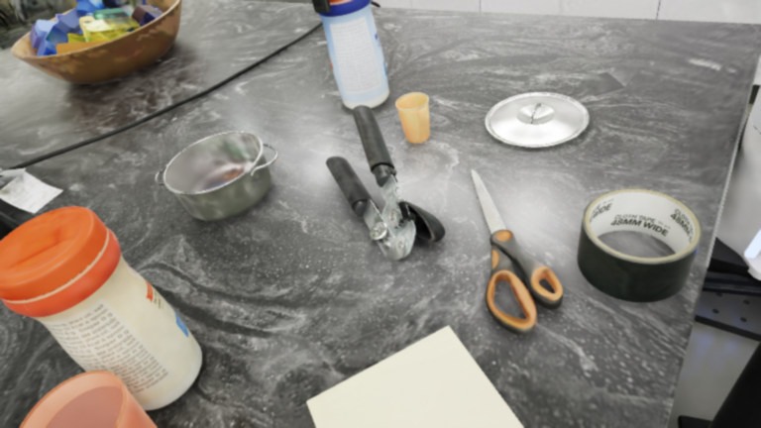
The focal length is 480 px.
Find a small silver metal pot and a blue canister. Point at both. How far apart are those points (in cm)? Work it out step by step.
Small silver metal pot: at (203, 186), depth ≈ 63.3 cm
Blue canister: at (364, 85), depth ≈ 66.9 cm
Difference in the image plane ≈ 25.4 cm
Depth difference = 66.9 − 63.3 = 3.6 cm
Total distance = √(difference in the image plane² + depth difference²) = √(25.4² + 3.6²) = 25.7 cm
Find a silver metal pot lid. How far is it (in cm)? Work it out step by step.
Pixel: (552, 122)
Edges: (485, 119), (589, 119)
Size in the image = 589 − 485 = 104 px
Actual size ≈ 12.3 cm
Distance from the camera = focal length × actual size ÷ size in the image = 480 × 12.3 ÷ 104 = 56.8 cm
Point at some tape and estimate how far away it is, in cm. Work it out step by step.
Pixel: (637, 211)
Edges: (629, 301), (648, 189)
Size in the image = √((648 − 629)² + (301 − 189)²) = 114 px
Actual size ≈ 9.8 cm
Distance from the camera = focal length × actual size ÷ size in the image = 480 × 9.8 ÷ 114 = 41.3 cm
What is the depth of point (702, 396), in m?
0.483
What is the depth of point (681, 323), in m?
0.371
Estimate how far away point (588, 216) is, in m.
0.404
